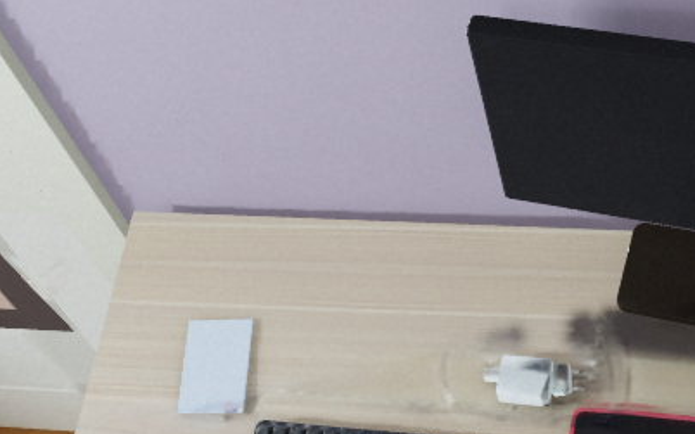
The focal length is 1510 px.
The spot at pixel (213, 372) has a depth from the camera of 171 cm.
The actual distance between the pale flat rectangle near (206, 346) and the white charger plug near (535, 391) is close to 39 cm.
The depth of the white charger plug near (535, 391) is 160 cm.
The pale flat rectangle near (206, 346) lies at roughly 173 cm from the camera.
